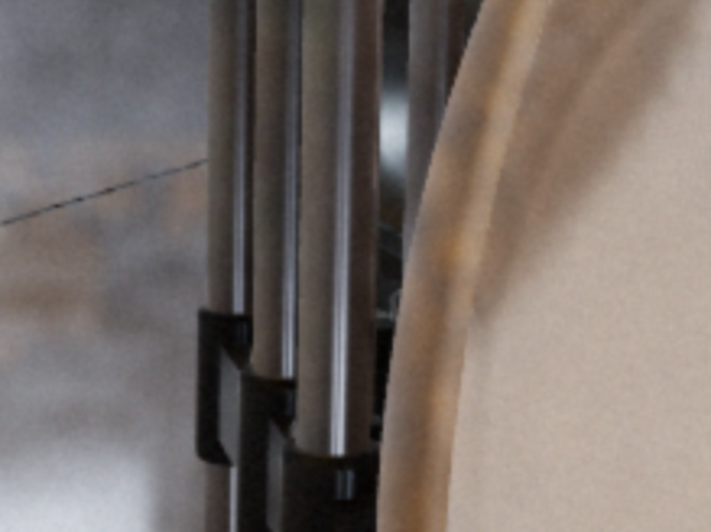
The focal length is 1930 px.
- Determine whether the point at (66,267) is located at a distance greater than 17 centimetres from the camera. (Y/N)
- Y
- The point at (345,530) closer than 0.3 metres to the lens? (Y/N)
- Y
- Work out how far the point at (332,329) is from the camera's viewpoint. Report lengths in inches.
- ~7.4 inches
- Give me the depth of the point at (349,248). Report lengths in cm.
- ~18.6 centimetres
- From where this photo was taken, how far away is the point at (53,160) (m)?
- ~0.381 metres
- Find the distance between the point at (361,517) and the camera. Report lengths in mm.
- ~186 millimetres
